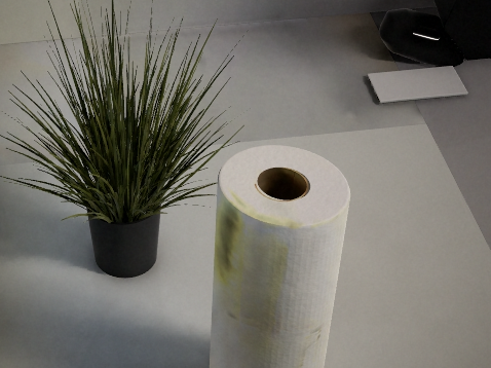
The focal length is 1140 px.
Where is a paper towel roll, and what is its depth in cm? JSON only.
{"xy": [262, 291], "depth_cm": 93.4}
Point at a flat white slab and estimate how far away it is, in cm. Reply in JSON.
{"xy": [394, 86], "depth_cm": 145.9}
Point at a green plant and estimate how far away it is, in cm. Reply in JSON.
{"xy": [131, 174], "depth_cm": 111.7}
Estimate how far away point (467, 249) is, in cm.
124.8
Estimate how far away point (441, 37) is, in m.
1.481
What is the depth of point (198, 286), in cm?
120.9
